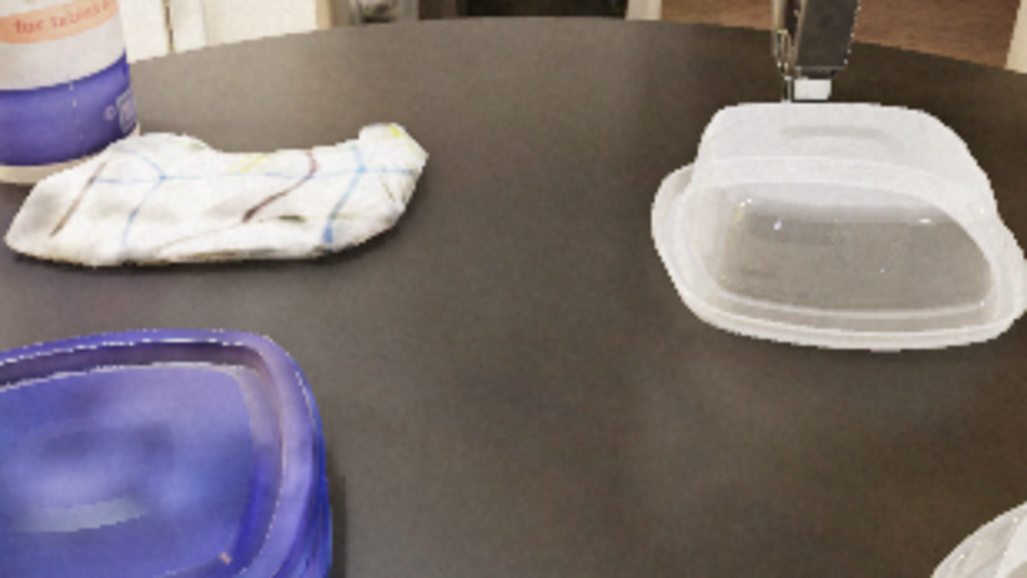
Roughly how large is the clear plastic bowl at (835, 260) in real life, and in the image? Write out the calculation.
True size ≈ 17.5 cm
Edges: (652, 225), (1003, 225)
Size in pixels = 1003 − 652 = 351 px
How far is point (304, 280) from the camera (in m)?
0.584
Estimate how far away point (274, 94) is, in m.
0.806
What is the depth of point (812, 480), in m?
0.439
